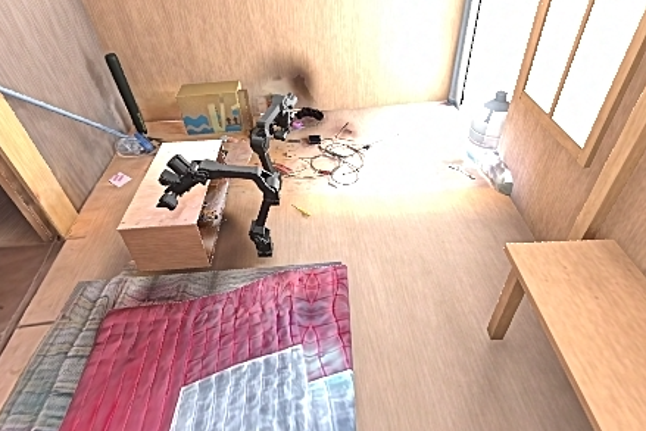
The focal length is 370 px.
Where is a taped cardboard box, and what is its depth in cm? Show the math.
Pixel: (219, 105)
Endpoints: (179, 110), (249, 104)
Apparent size = sqrt((249 - 179)**2 + (110 - 104)**2) = 70 px
Real size ~ 45.0 cm
Distance = focal length * real size / apparent size = 370 * 45.0 / 70 = 237.9 cm
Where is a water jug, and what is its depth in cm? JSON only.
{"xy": [490, 116], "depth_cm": 196.6}
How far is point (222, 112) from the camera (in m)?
2.447
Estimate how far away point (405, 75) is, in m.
2.639
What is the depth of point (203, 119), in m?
2.466
